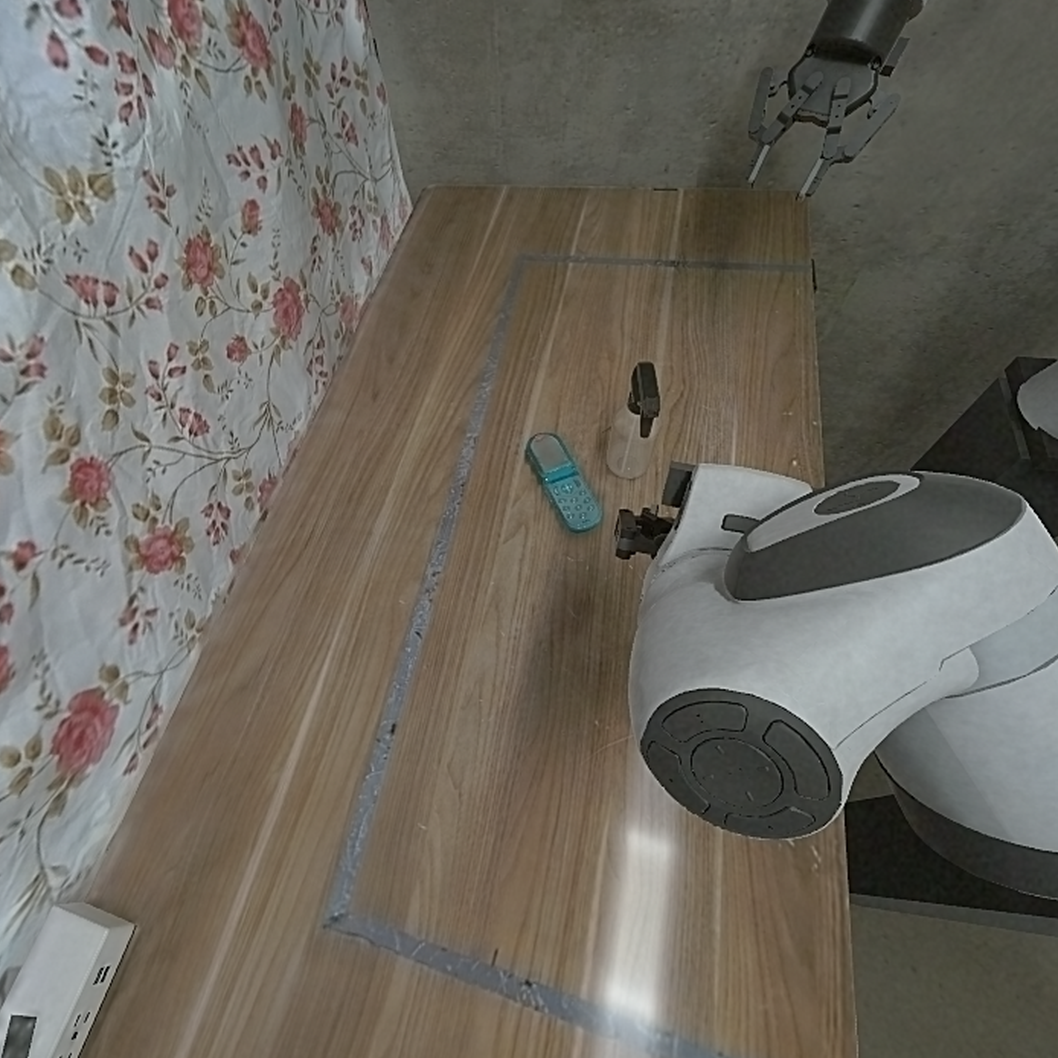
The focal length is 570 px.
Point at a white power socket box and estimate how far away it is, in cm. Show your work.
Location: (12, 1049)
Opposite edges: (11, 987), (91, 1027)
Size in the image = √((91 − 11)² + (1027 − 987)²) = 89 px
True size ≈ 8.3 cm
Distance = focal length × true size / size in the image = 570 × 8.3 / 89 = 53.2 cm
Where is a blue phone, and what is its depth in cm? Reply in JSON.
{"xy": [573, 517], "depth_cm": 74.2}
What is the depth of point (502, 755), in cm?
62.5
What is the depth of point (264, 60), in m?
0.722
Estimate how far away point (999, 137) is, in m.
0.917
